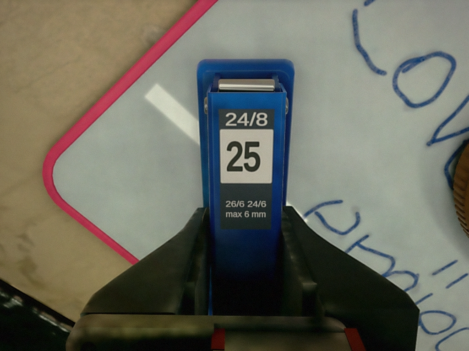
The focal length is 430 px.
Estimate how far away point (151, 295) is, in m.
0.10
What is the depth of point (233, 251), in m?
0.14
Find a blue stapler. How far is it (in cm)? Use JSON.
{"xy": [247, 160], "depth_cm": 13.4}
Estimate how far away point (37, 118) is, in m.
0.22
